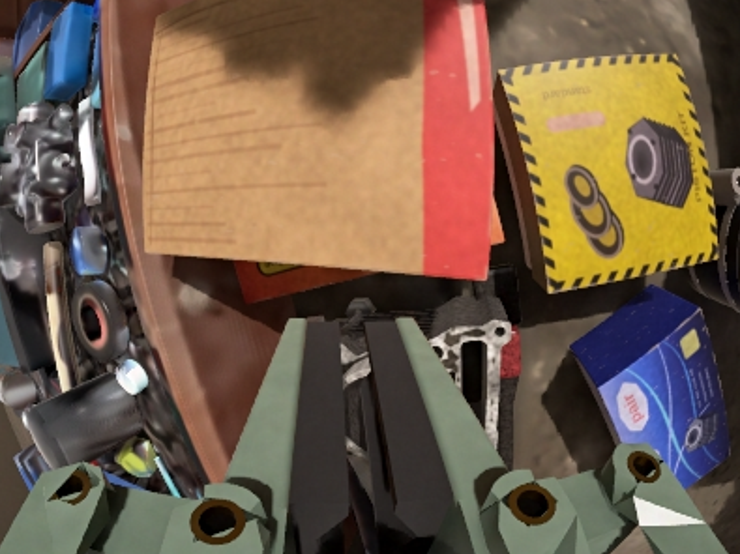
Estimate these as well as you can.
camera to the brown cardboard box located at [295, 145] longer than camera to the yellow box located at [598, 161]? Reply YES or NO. NO.
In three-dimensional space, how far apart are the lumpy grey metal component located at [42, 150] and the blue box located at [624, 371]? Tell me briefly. They're about 0.443 m apart.
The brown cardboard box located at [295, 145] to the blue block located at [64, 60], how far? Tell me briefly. Close to 0.261 m.
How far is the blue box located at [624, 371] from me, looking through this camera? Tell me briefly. The blue box located at [624, 371] sits about 0.178 m away.
